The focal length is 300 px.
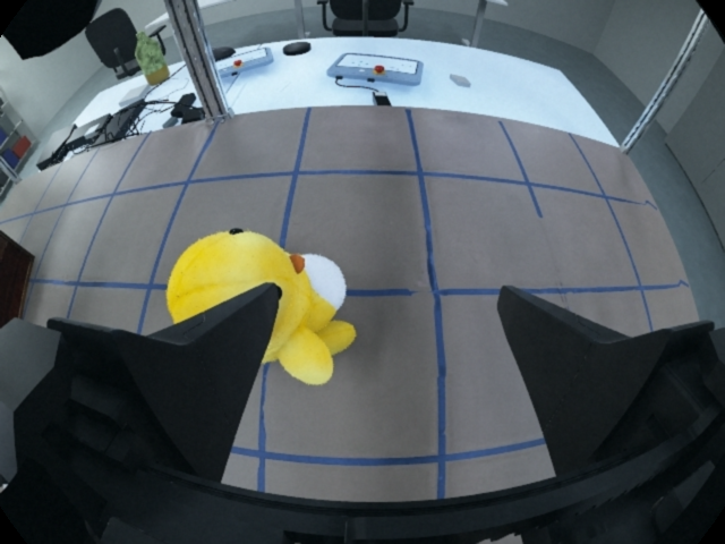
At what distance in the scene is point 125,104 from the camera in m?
0.89

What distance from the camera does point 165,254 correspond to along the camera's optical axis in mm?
462

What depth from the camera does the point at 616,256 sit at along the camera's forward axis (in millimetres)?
467

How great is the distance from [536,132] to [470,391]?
2.181 ft

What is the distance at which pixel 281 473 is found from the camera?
32.0 cm

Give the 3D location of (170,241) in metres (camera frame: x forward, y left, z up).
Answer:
(0.474, 0.358, 0.056)

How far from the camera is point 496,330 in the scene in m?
0.41

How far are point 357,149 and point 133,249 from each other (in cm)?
50.0

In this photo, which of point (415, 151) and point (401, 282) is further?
point (415, 151)

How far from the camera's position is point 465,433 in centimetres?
34.4

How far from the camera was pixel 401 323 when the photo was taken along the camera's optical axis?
0.41 metres

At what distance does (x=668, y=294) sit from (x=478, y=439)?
58.9cm

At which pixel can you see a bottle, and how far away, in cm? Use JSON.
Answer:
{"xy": [153, 67], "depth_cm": 86.5}

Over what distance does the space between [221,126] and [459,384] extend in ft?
2.46

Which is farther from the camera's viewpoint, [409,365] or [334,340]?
[409,365]

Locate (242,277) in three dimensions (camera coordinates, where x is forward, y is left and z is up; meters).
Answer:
(0.201, 0.086, -0.004)

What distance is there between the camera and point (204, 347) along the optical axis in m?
0.06

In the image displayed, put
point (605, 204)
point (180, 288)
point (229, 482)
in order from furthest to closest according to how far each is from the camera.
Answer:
point (605, 204)
point (229, 482)
point (180, 288)
